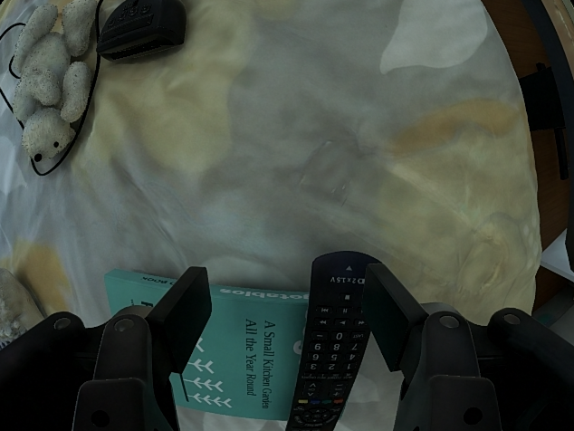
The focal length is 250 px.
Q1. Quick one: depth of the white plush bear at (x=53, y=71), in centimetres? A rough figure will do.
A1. 14 cm

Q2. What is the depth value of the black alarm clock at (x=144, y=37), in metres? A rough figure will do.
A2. 0.15 m

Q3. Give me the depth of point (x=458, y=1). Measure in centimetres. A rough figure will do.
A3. 14 cm

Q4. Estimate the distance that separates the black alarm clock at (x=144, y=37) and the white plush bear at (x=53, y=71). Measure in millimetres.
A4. 124 mm

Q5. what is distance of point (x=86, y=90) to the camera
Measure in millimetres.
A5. 173 mm

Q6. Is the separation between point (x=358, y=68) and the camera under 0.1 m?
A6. no

